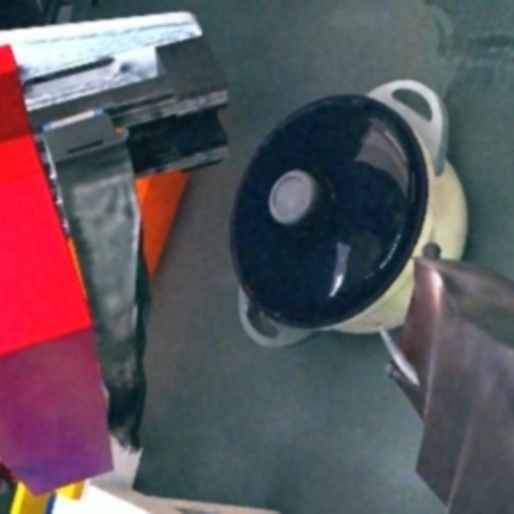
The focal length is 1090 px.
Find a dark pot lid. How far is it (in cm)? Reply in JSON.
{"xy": [347, 157], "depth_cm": 52.0}
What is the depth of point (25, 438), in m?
0.233
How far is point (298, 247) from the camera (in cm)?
52.7
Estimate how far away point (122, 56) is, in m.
0.320
